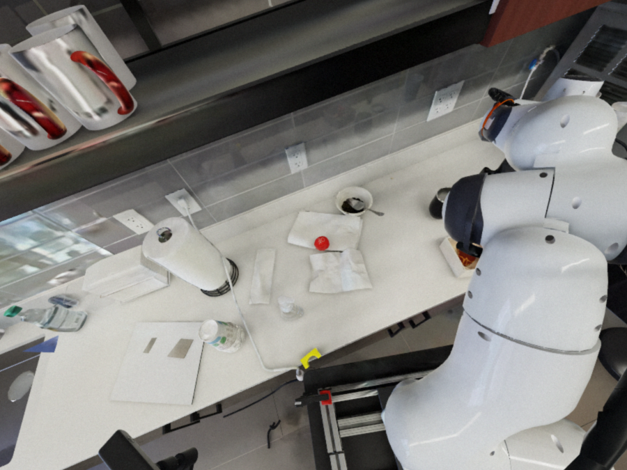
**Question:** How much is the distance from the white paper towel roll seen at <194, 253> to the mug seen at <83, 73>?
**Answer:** 47.2 cm

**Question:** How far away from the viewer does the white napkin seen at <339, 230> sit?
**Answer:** 93.9 cm

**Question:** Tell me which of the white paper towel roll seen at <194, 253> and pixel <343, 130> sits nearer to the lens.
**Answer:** the white paper towel roll seen at <194, 253>

